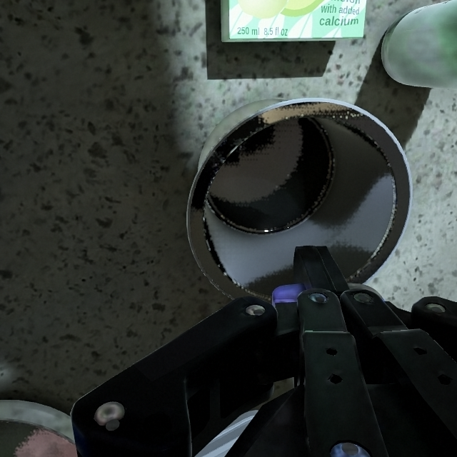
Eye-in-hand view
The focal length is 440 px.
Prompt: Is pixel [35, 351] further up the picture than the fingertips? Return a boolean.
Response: False

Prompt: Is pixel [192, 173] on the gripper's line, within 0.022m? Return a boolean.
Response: False

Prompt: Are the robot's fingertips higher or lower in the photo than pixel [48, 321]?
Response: Higher

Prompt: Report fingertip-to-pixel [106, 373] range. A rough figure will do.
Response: 0.20m

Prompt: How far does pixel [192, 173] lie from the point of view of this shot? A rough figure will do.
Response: 0.26m

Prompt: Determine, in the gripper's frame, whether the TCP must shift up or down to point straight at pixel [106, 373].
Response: Down

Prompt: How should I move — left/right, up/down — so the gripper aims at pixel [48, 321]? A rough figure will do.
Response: 0.15m to the left; 0.09m down

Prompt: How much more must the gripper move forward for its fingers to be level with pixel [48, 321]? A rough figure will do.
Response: 0.10m

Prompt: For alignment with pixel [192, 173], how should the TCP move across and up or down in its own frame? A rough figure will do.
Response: 0.05m to the left; 0.01m up

